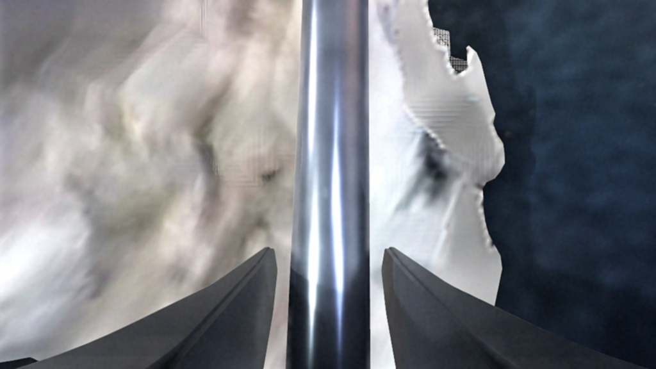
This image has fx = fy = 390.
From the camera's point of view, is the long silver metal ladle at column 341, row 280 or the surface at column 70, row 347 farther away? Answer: The surface at column 70, row 347.
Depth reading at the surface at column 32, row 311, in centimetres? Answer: Roughly 13.8 cm.
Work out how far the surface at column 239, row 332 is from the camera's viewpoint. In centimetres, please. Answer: Roughly 7.3 cm.
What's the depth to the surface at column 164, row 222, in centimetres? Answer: Roughly 16.2 cm.
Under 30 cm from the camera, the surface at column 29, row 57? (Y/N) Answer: Y.
